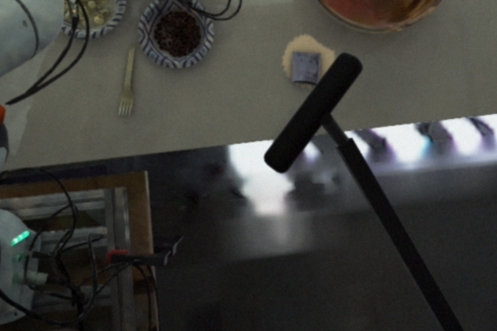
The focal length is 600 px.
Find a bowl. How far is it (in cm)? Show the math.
Position in the image: (162, 9)
Opposite edges: (141, 16), (206, 53)
Span in pixels = √((206 - 141)² + (53 - 16)²) = 75 px
True span ≈ 14.7 cm
Distance = focal length × true span / span in pixels = 600 × 14.7 / 75 = 117.6 cm
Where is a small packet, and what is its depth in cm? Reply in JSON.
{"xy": [311, 69], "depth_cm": 125.5}
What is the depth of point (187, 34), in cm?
123.7
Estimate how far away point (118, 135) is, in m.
1.216
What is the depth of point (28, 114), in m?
1.200
